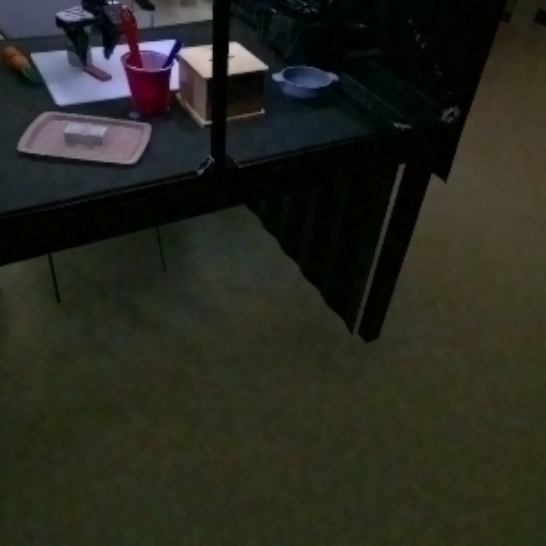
[INFO] distance from camera to the red cup near column 146, row 92: 1.10 metres
[INFO] distance from camera to the pinkish beige tray near column 128, row 132: 1.09 metres
[INFO] distance from camera to pixel column 363, row 247: 1.57 metres
[INFO] distance from camera to pixel column 188, row 116: 1.17 metres
[INFO] distance from camera to the grey blue pot near column 305, row 78: 1.31 metres
[INFO] distance from camera to pixel column 426, row 112: 1.29 metres
[INFO] pixel column 62, row 154 distance from the grey blue pot near column 305, row 78: 0.61 metres
